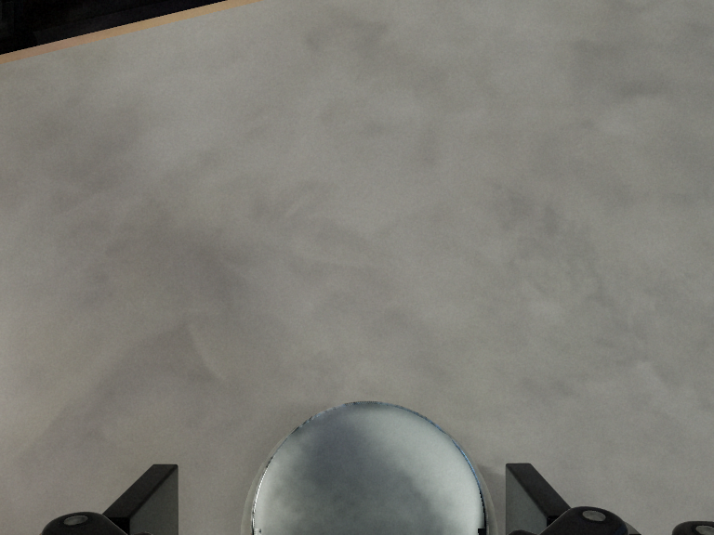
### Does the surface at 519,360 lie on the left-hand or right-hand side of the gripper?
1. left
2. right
2.

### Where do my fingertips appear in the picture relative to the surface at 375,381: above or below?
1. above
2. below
2.

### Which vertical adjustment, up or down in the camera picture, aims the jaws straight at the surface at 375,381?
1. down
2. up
2.

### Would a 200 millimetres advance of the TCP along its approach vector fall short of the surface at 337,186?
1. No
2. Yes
1.

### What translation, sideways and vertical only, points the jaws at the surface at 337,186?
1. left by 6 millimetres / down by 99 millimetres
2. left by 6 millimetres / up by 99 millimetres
2.

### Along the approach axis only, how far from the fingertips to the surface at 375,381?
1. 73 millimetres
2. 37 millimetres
1.

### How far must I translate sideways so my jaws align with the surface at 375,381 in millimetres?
right by 11 millimetres

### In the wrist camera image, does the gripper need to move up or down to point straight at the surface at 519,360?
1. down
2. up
2.

